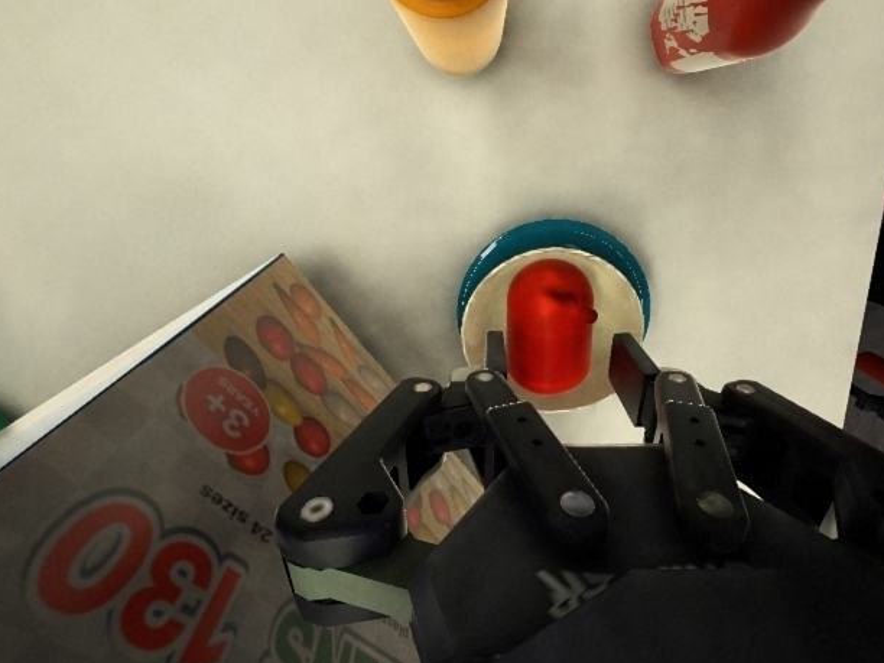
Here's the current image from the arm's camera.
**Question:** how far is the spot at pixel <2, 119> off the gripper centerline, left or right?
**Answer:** 23.9 cm left

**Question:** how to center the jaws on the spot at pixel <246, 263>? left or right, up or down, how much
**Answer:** 15.0 cm left and 2.4 cm up

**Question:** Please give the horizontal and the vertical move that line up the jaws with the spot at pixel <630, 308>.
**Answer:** 3.7 cm right and 1.1 cm up

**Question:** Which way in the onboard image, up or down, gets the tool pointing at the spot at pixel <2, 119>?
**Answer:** up

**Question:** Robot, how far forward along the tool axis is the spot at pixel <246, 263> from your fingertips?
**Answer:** approximately 5.7 cm

